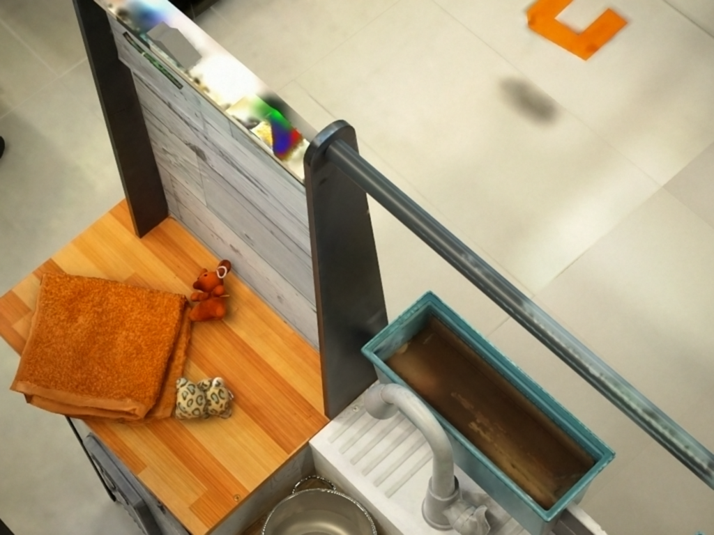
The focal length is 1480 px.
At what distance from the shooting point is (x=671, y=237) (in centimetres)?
243.1

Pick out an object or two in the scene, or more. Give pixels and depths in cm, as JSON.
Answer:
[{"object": "empty blue planter", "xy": [459, 377], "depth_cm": 155.2}, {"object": "leopard print plush", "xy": [202, 407], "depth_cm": 165.6}, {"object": "orange plush toy", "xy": [210, 311], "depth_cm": 171.9}, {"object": "orange towel", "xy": [90, 363], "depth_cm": 170.2}, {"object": "gray faucet spout", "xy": [386, 400], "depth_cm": 148.1}]

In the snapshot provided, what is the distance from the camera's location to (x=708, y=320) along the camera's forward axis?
2353 millimetres

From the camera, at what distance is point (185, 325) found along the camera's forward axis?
1.728 m

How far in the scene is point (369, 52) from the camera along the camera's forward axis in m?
2.646

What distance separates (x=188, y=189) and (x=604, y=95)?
110.4 centimetres

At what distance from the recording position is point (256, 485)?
5.380 ft

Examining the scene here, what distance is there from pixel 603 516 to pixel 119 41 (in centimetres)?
110.8

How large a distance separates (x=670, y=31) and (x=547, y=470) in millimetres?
1349

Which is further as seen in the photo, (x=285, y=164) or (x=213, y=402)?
(x=213, y=402)

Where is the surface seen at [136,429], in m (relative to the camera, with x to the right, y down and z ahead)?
(-0.251, 0.184, 1.680)

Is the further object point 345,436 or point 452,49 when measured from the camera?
point 452,49

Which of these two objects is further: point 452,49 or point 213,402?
point 452,49

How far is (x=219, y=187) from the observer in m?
1.595

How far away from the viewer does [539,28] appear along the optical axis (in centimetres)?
265.3

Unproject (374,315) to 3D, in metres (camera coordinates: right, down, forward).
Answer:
(0.018, 0.051, 1.565)

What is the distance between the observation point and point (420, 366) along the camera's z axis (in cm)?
156.0

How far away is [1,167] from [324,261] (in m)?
1.327
